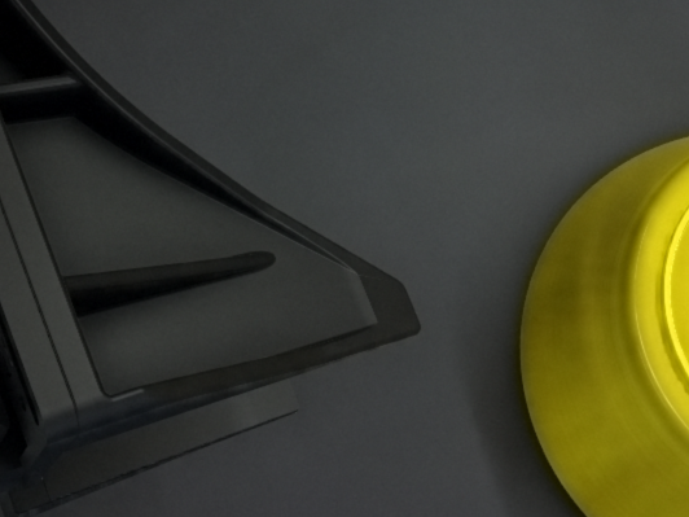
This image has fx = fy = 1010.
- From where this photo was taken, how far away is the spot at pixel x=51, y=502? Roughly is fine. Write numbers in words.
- Twenty-five centimetres.
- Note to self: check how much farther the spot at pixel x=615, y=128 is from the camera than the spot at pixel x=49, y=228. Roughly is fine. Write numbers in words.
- Twenty centimetres.
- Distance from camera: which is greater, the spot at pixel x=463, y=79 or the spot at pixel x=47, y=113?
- The spot at pixel x=463, y=79.
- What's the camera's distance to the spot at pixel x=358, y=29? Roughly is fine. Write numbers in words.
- Forty centimetres.
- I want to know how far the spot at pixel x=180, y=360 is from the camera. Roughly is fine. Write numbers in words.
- Nineteen centimetres.
